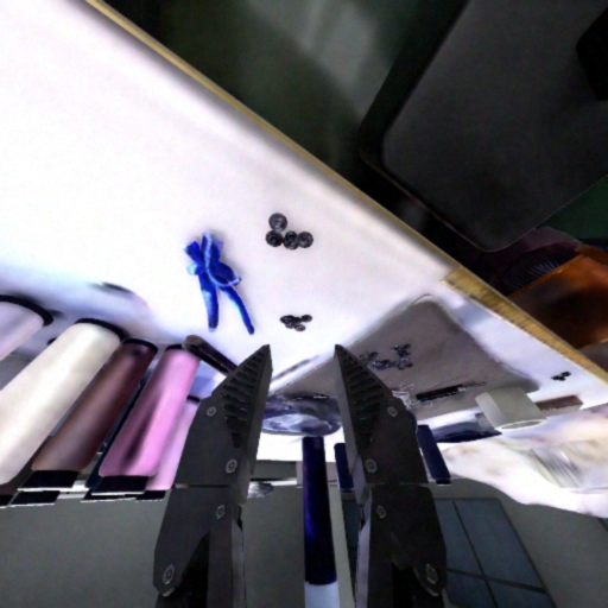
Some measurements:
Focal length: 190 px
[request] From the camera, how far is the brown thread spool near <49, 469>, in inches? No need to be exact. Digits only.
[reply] 4
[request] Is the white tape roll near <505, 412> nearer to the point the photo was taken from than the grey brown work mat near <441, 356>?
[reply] no
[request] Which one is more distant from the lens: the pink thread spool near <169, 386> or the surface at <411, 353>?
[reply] surface at <411, 353>
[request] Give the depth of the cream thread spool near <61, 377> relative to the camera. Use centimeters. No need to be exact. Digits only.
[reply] 13
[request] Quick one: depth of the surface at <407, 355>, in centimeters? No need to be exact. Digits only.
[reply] 21
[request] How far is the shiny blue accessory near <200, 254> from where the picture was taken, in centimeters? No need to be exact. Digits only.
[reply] 11
